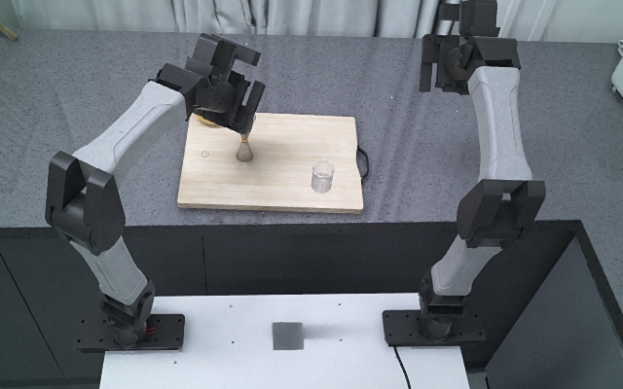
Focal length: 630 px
Estimate how far from the lens the clear glass beaker at (x=322, y=174) is. Roughly is fine.
=> The scene depth at the clear glass beaker at (x=322, y=174) is 1.3 metres.
Estimate the camera's range to the silver metal jigger at (x=245, y=154). Roughly is fine.
=> The distance between the lens and the silver metal jigger at (x=245, y=154) is 1.3 metres.
How far from the camera would you say point (x=395, y=196) is? Roughly is fine.
=> Along the camera's viewing axis, point (x=395, y=196) is 1.3 metres out.
what depth is point (x=18, y=151) at
Roughly is fine.
=> In camera coordinates, point (x=18, y=151) has a depth of 1.3 metres.
How far does the camera sit from point (x=594, y=371)? Roughly is fine.
=> From the lens, point (x=594, y=371) is about 1.3 metres away.
How far is point (x=5, y=100) from where the picture was taken? Roughly is fine.
=> Looking through the camera, point (x=5, y=100) is about 1.4 metres away.
How far into the scene is point (x=540, y=235), counting from the camera? Roughly is fine.
=> Along the camera's viewing axis, point (x=540, y=235) is 1.4 metres out.
